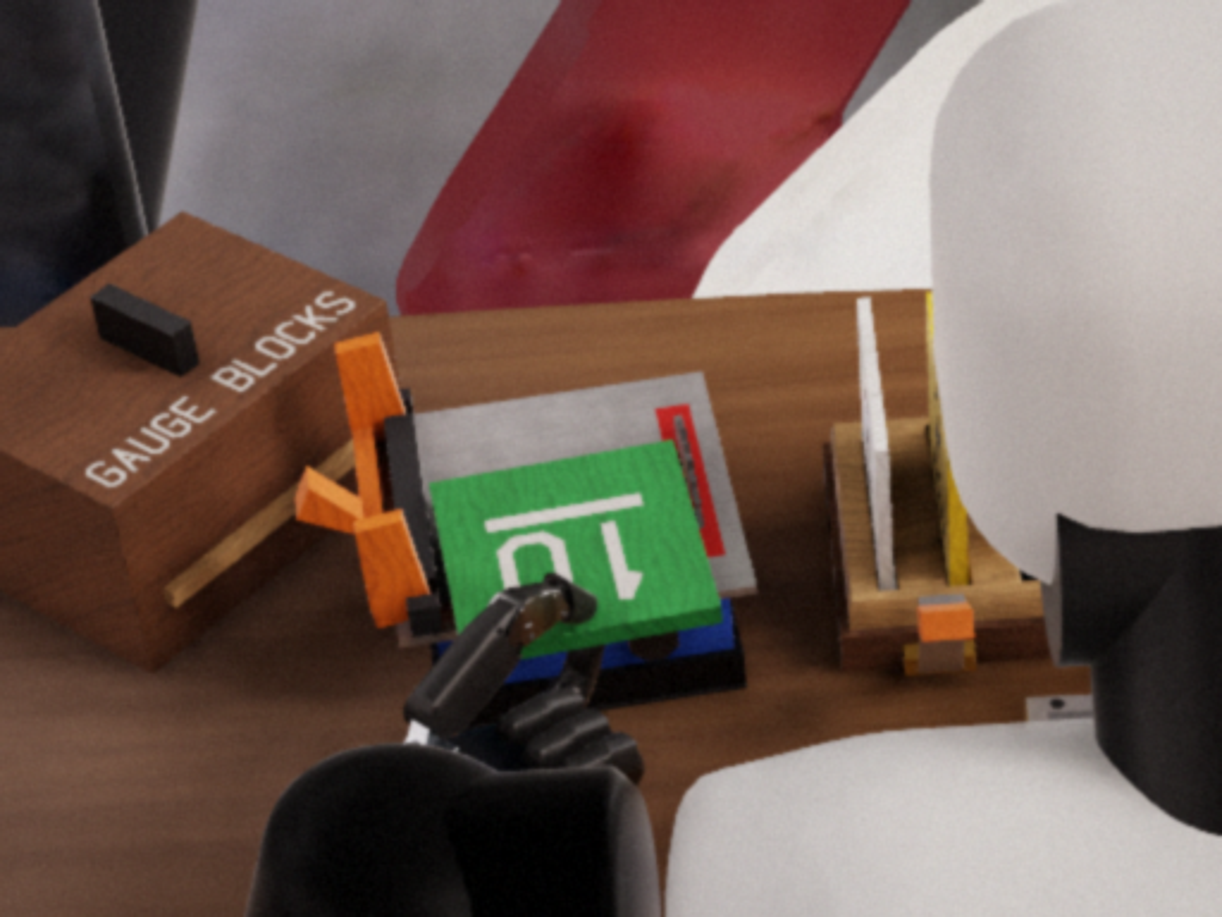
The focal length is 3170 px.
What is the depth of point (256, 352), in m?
1.502
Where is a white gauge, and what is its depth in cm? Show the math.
Pixel: (879, 452)
Edge pixels: (861, 298), (890, 589)
Size in pixels = √((890 − 861)² + (589 − 298)²) = 292 px
Actual size ≈ 13.7 cm
Depth = focal length × actual size ÷ size in pixels = 3170 × 13.7 ÷ 292 = 148.7 cm
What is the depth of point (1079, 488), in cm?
81.5
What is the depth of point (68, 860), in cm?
139.8
